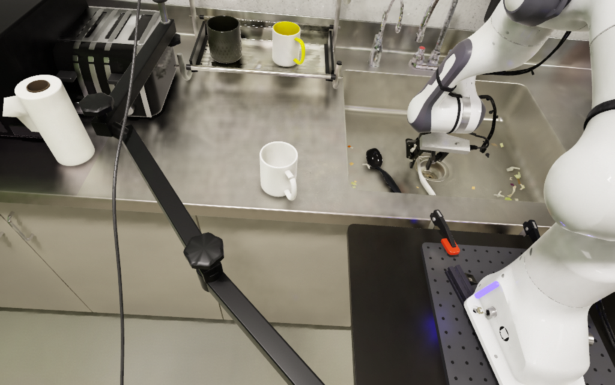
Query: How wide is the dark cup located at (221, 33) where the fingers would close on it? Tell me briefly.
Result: I'd say 3.8 inches.
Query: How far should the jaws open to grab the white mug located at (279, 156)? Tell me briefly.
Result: About 3.2 inches across.
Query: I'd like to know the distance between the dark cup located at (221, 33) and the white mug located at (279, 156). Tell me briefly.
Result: Looks like 17.4 inches.
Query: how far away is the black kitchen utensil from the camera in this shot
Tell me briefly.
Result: Looks like 47.0 inches.
